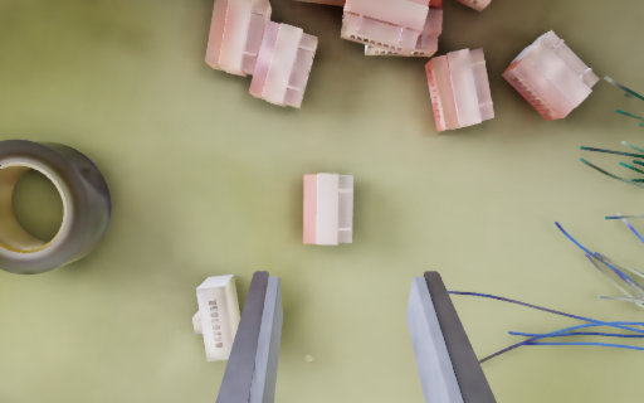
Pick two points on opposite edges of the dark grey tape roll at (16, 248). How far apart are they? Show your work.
Physical size ~ 5.5 cm
Opposite edges: (55, 142), (55, 268)
Apparent size = 268 - 142 = 126 px
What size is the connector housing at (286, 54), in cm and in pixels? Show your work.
Physical size ~ 3.2 cm
Opposite edges: (273, 103), (294, 26)
Apparent size = sqrt((294 - 273)**2 + (103 - 26)**2) = 80 px
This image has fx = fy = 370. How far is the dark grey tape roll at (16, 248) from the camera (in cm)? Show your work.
Distance = focal length * physical size / apparent size = 370 * 5.5 / 126 = 16.2 cm
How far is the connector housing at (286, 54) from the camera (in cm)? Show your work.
Distance = focal length * physical size / apparent size = 370 * 3.2 / 80 = 14.8 cm
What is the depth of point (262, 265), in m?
0.179
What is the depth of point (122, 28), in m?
0.168
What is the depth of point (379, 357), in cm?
18.3
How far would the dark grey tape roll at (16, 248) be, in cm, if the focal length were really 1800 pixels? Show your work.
Distance = focal length * physical size / apparent size = 1800 * 5.5 / 126 = 78.6 cm
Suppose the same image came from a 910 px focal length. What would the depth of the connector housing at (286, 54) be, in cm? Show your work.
Distance = focal length * physical size / apparent size = 910 * 3.2 / 80 = 36.4 cm
